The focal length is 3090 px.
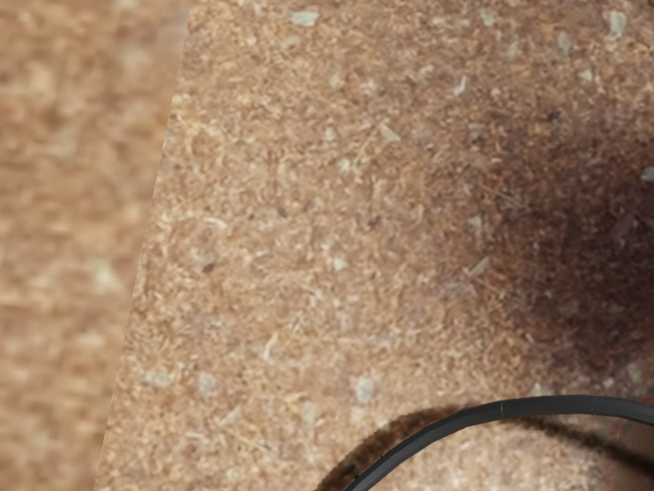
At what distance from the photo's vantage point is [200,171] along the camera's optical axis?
123.1 centimetres

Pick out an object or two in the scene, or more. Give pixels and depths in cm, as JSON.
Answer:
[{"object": "thin black cord", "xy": [462, 419], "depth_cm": 115.2}]

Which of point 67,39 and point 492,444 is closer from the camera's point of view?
point 492,444

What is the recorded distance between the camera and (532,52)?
1.246m

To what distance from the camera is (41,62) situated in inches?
49.36

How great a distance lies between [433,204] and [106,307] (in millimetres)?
135

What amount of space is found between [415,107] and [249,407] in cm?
14.3

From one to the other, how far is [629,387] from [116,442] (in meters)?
0.198

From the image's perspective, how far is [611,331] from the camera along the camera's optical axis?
3.911 feet

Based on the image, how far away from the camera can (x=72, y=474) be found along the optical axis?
3.868 ft

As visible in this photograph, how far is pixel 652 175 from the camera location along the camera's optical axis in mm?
1220

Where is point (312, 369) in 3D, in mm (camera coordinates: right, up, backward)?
(-5, -48, -1195)

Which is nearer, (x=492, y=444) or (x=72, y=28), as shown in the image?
(x=492, y=444)

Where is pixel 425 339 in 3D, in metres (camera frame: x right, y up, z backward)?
(0.038, -0.036, -1.198)

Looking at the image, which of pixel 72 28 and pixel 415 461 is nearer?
pixel 415 461

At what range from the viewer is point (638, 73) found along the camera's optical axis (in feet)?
4.067

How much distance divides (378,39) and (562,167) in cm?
9.4

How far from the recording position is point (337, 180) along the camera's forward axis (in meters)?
1.227
